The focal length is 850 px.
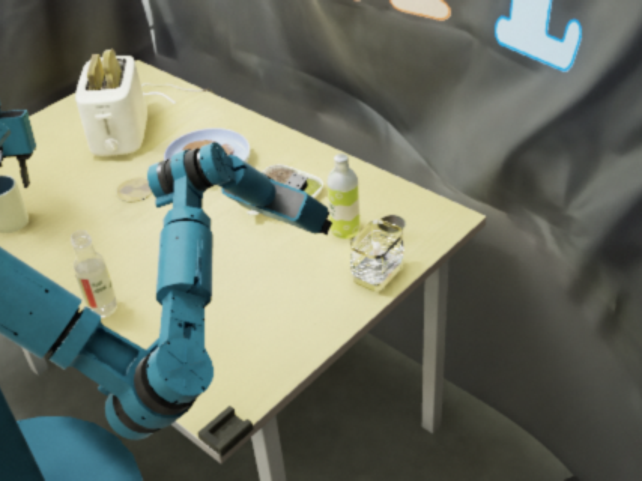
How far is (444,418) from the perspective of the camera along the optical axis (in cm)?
236.6

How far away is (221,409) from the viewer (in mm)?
1511

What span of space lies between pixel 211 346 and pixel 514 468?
1.019 meters

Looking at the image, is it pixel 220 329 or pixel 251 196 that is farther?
pixel 220 329

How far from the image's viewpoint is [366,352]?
2.568 m

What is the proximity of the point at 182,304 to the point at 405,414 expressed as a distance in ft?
4.858

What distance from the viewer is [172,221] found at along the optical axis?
3.549 feet

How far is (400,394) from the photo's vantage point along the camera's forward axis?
2439mm

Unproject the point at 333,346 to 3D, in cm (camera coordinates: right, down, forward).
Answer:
(2.3, 20.0, 160.7)

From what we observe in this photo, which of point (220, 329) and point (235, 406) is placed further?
point (220, 329)

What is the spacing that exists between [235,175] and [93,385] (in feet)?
5.147

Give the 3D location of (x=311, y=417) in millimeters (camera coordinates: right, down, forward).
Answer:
(-25, 498, 2400)

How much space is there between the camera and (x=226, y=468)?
2291 millimetres

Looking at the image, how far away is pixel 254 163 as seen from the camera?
6.799ft

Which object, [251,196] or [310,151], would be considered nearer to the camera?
[251,196]

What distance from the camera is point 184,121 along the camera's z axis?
223.6cm

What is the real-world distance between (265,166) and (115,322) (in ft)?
1.876
